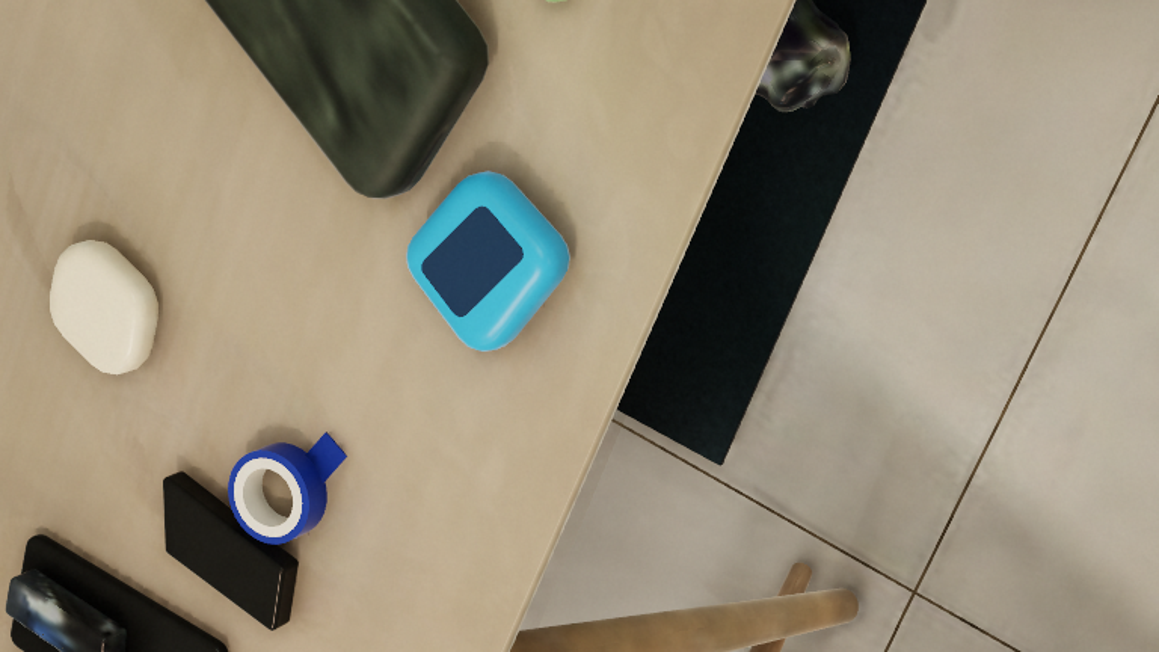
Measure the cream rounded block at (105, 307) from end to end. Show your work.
Actual size ~ 6.9 cm
Edge pixels: (57, 259), (150, 352)
Apparent size = sqrt((150 - 57)**2 + (352 - 259)**2) = 132 px
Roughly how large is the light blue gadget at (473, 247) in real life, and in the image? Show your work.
Actual size ~ 6.8 cm
Edge pixels: (435, 209), (537, 311)
Apparent size = sqrt((537 - 435)**2 + (311 - 209)**2) = 144 px
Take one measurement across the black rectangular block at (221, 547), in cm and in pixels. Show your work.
Actual size ~ 8.8 cm
Edge pixels: (163, 502), (292, 602)
Apparent size = sqrt((292 - 163)**2 + (602 - 502)**2) = 163 px
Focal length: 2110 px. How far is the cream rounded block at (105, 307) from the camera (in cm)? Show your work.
Distance = focal length * actual size / apparent size = 2110 * 6.9 / 132 = 110.3 cm
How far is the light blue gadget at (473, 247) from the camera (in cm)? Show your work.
Distance = focal length * actual size / apparent size = 2110 * 6.8 / 144 = 99.6 cm
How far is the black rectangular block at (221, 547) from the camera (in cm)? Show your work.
Distance = focal length * actual size / apparent size = 2110 * 8.8 / 163 = 113.9 cm
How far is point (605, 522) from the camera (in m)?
1.884
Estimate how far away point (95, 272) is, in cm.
110.3
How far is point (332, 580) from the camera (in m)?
1.098
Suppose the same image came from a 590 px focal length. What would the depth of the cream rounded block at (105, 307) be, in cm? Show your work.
Distance = focal length * actual size / apparent size = 590 * 6.9 / 132 = 30.8 cm
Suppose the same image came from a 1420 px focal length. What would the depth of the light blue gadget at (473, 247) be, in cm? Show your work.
Distance = focal length * actual size / apparent size = 1420 * 6.8 / 144 = 67.1 cm
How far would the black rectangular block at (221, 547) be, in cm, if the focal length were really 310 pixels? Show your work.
Distance = focal length * actual size / apparent size = 310 * 8.8 / 163 = 16.7 cm
